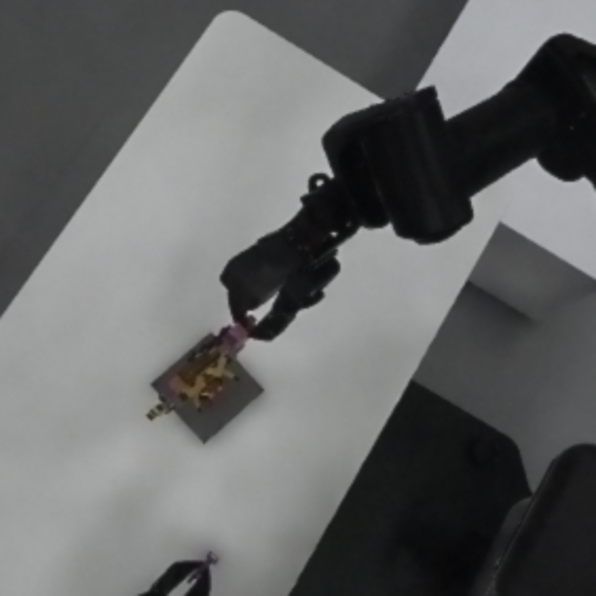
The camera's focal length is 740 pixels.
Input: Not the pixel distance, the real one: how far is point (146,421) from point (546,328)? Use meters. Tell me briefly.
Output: Going straight from point (146,421) to point (546,328) covers 1.30 m.
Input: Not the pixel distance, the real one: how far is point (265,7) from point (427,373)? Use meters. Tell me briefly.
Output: Going straight from point (265,7) to point (427,373) covers 1.16 m.
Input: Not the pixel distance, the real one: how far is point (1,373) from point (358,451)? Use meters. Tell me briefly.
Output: Going straight from point (1,373) to point (358,451) covers 0.56 m.
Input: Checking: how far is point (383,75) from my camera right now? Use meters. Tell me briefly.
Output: The camera's distance to point (383,75) comes out to 2.19 m.
